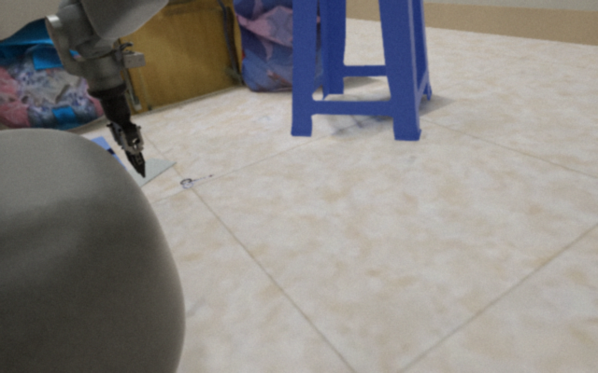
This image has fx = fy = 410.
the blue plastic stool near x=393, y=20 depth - 86.9cm.
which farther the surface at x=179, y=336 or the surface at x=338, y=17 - The surface at x=338, y=17.
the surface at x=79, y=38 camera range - 69.8cm.
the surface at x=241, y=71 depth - 147.8cm.
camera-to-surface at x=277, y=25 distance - 126.7cm.
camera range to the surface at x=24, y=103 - 122.4cm.
